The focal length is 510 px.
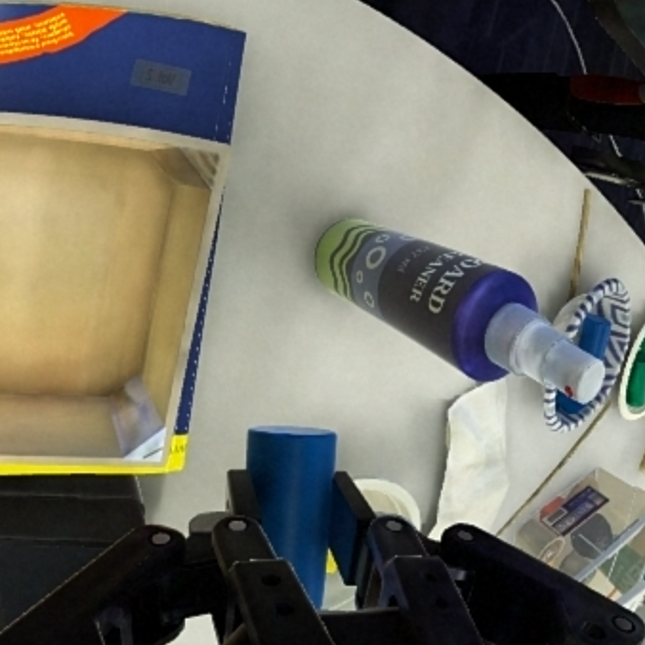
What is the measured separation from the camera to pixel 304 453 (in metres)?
0.148

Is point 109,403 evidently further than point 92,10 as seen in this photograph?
Yes

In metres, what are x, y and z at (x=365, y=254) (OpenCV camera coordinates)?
(0.023, -0.036, 0.274)

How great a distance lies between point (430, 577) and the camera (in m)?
0.091

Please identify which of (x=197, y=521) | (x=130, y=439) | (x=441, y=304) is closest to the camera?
(x=197, y=521)

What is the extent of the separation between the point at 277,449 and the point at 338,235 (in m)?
0.181

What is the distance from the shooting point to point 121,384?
0.240m

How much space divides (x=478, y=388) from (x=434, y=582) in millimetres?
356

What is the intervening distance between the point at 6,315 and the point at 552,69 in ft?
5.255

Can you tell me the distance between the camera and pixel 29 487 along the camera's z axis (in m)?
0.249

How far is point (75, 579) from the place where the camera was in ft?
0.263

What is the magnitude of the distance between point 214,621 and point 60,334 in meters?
0.164

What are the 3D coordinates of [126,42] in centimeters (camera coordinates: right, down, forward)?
(-7.6, -13.0, 19.8)

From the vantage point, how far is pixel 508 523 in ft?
1.766

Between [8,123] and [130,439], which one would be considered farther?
[130,439]

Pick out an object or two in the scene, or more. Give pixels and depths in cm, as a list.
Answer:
- purple spray bottle (445, 306): 21.7 cm
- wooden box (39, 310): 21.0 cm

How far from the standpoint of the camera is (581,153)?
416 millimetres

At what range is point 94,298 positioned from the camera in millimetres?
222
